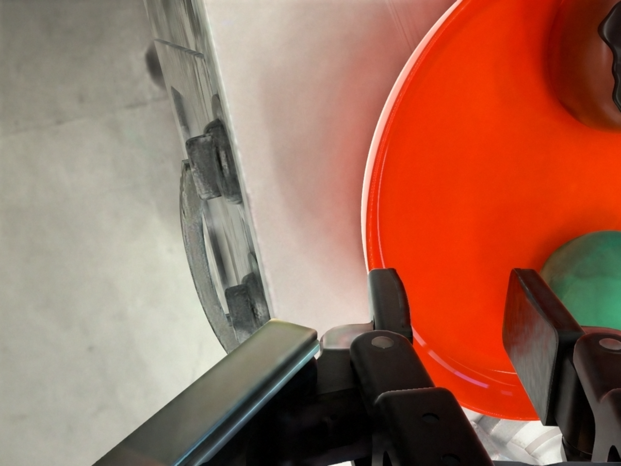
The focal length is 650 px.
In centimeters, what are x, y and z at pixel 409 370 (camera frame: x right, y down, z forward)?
(1.7, 2.4, 11.3)

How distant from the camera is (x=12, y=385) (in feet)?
2.281

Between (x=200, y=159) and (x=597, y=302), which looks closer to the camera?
(x=597, y=302)

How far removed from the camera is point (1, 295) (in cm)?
66.3

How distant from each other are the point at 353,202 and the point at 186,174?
0.116 m

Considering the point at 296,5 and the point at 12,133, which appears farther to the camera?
the point at 12,133

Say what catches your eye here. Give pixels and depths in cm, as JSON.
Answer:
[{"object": "toy oven knob", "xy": [222, 182], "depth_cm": 27.7}]

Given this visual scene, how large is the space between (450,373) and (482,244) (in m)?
0.052

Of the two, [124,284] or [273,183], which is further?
[124,284]

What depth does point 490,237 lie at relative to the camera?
244 mm

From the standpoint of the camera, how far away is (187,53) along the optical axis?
35.9cm

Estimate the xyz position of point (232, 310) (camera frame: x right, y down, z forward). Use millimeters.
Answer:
(-38, 37, 312)

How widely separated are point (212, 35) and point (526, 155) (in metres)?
0.120

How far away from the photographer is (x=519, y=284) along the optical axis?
0.504 ft

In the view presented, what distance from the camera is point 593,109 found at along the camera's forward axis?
0.216 metres

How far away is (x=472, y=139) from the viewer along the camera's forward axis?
0.229m

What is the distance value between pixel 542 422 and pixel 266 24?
0.155m

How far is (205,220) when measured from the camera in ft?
1.858
